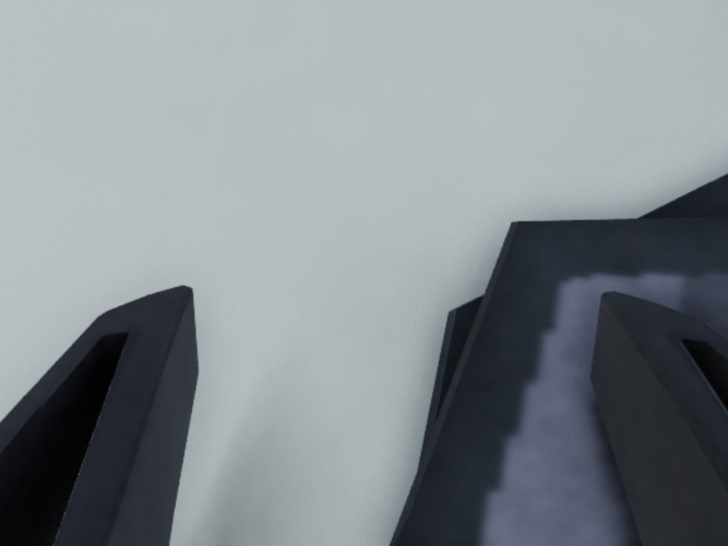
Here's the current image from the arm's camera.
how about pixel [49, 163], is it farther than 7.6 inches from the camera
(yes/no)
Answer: no
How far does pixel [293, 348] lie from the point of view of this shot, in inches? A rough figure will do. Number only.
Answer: 5
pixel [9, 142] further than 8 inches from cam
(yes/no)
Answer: no
